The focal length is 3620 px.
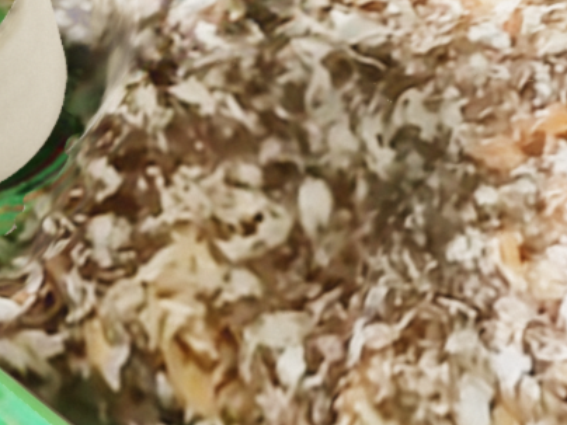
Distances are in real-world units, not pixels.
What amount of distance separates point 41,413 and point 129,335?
0.181ft

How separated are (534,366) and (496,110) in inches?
3.56

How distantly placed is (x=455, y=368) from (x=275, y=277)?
7.7 cm

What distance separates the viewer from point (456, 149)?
1.218 meters

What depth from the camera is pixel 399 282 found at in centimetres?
121.0

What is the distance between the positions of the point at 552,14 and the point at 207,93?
0.395 ft

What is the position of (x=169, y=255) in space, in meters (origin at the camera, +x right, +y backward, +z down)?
(-0.039, -1.234, 0.015)

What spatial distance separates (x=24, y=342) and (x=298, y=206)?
0.105 meters

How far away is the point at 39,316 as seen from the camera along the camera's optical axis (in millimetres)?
1242

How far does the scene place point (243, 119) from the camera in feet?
4.061

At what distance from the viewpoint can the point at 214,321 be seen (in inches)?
48.60

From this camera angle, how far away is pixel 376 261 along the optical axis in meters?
1.217

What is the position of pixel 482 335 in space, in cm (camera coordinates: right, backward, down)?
(6.6, -119.5, 4.1)

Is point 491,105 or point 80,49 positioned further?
point 80,49

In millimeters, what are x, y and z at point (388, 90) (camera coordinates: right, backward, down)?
(36, -1232, -42)

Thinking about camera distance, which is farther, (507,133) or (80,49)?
(80,49)

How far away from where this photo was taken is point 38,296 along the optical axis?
48.95 inches

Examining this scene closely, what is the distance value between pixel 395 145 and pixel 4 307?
14.5 cm

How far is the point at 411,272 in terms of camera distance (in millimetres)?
1210

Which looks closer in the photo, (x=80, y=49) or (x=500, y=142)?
(x=500, y=142)

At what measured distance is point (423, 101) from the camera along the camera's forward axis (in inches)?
48.26
